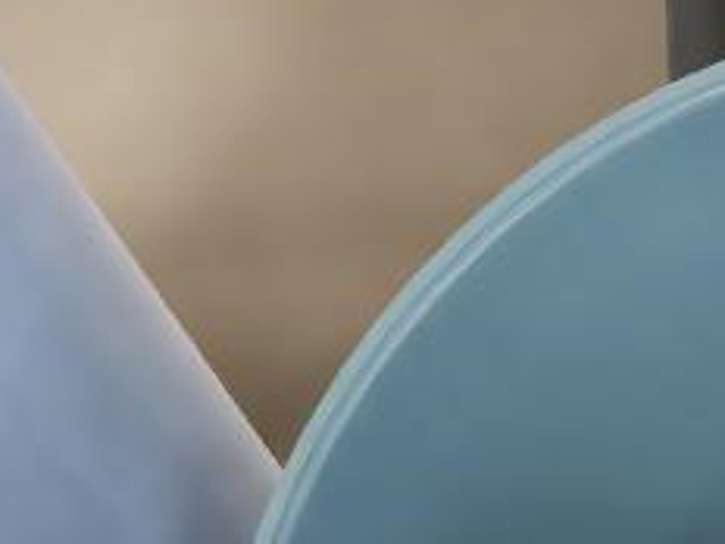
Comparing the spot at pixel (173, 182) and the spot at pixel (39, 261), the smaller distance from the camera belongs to the spot at pixel (39, 261).
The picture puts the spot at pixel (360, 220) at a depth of twenty-four inches.
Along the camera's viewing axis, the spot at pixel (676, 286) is nineteen inches out.
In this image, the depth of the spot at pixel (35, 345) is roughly twenty inches.
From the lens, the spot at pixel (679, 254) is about nineteen inches away.
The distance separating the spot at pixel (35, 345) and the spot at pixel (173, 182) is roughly four inches.
